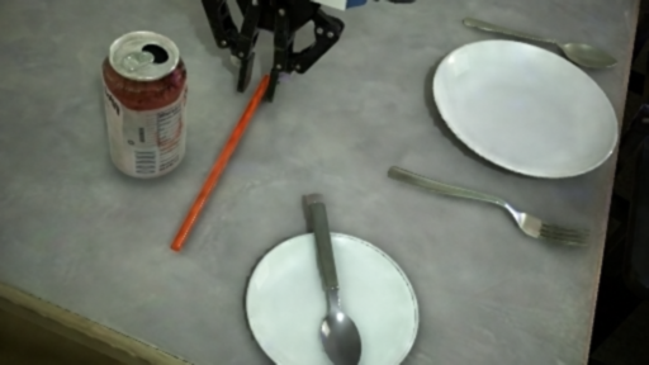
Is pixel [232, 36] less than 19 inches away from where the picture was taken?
No.

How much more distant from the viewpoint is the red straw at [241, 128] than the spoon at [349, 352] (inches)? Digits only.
5.1

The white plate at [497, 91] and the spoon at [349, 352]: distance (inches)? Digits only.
14.3

